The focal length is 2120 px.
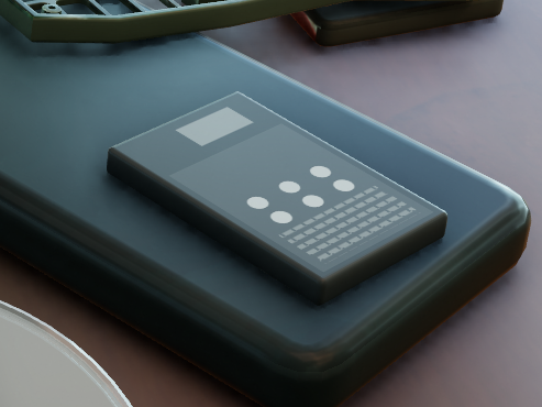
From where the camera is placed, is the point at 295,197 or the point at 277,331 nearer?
the point at 277,331

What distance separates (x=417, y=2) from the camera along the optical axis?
480mm

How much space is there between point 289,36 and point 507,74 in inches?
1.94

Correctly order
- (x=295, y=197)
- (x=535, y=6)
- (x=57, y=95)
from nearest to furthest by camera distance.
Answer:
1. (x=295, y=197)
2. (x=57, y=95)
3. (x=535, y=6)

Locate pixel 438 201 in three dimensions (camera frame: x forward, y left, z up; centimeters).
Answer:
(39.7, -3.1, 0.0)

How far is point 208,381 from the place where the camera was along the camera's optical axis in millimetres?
369

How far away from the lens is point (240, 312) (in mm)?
361

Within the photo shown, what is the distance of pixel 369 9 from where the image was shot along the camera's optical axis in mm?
474

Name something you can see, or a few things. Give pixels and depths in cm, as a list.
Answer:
- dark grey electronic module (296, 200): 38.2 cm

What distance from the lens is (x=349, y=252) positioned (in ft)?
1.213

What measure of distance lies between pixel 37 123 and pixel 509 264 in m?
0.093

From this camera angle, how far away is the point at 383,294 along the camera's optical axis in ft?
1.216

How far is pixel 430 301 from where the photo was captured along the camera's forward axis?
1.233 feet

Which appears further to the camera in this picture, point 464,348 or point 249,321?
point 464,348

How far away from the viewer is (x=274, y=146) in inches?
15.60

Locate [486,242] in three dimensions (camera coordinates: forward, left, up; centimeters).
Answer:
(38.9, -4.0, -0.7)

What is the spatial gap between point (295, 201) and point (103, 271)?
37 mm
